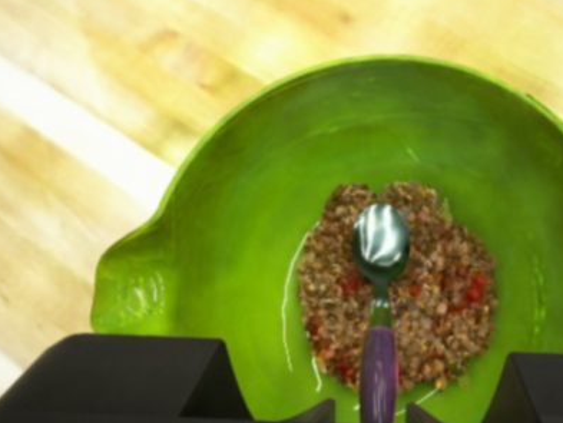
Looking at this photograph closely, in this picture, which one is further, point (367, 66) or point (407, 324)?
point (407, 324)

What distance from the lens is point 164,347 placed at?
0.176 feet

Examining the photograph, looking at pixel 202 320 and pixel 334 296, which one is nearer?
pixel 202 320

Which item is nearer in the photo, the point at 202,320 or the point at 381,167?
the point at 202,320

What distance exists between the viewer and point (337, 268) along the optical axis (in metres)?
0.241

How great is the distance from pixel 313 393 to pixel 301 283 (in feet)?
0.183

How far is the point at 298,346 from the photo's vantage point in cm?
23.5

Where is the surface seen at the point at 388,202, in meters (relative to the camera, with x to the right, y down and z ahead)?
(0.062, -0.005, 0.249)

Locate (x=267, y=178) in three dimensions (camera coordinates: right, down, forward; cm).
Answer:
(-0.5, -1.7, 23.4)

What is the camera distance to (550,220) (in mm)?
194

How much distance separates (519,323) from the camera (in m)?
0.205

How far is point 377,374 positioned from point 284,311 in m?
0.080

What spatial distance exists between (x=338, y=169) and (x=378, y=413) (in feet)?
0.427

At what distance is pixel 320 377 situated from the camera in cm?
22.8

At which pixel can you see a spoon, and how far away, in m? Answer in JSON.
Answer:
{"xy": [390, 234], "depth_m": 0.241}

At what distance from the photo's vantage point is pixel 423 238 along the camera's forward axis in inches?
9.16

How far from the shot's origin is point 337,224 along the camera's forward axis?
0.821 ft
